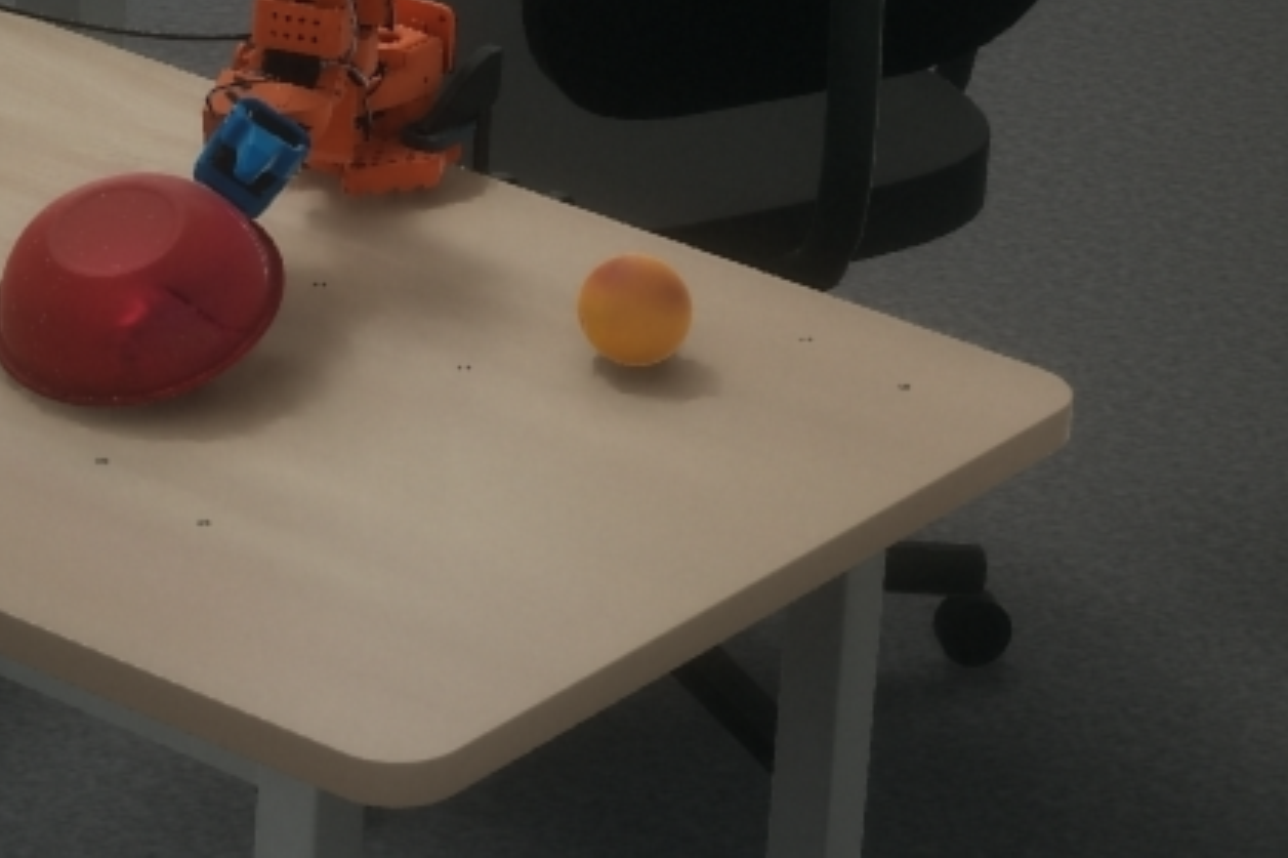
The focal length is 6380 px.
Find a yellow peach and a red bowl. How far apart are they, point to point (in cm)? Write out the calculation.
Yellow peach: pixel (656, 305), depth ≈ 348.9 cm
Red bowl: pixel (93, 262), depth ≈ 342.7 cm
Difference across the image ≈ 30.3 cm
Depth difference = 348.9 - 342.7 = 6.2 cm
Straight-line distance = sqrt(difference across the image^2 + depth difference^2) = sqrt(30.3^2 + 6.2^2) = 30.9 cm
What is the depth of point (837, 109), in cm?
431.5
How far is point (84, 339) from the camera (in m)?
3.41
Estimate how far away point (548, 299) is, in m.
3.60
